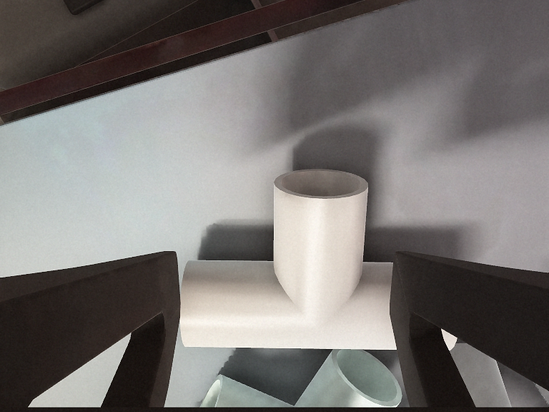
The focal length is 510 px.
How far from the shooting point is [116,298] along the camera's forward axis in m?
0.067

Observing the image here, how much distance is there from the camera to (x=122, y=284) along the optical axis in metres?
0.069

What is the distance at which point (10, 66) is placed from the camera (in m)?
0.550

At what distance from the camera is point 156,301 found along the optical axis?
0.279 feet

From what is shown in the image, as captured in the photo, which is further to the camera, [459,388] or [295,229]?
[295,229]

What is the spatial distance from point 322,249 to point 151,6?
0.484 m

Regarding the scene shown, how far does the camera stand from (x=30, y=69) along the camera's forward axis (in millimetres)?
557

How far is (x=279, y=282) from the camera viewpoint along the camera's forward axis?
13.5cm

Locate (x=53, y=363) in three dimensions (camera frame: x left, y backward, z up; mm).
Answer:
(22, -50, -15)

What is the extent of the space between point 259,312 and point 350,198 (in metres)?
0.038

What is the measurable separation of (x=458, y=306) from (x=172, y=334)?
0.054m

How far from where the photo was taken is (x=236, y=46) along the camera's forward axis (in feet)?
1.573

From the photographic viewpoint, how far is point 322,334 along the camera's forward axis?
0.134m

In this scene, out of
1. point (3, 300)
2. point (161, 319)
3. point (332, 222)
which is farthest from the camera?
point (332, 222)

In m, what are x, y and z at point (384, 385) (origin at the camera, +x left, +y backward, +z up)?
(-0.034, -0.159, -0.055)

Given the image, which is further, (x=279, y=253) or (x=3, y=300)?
(x=279, y=253)

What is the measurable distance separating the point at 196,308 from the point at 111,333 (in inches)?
2.69
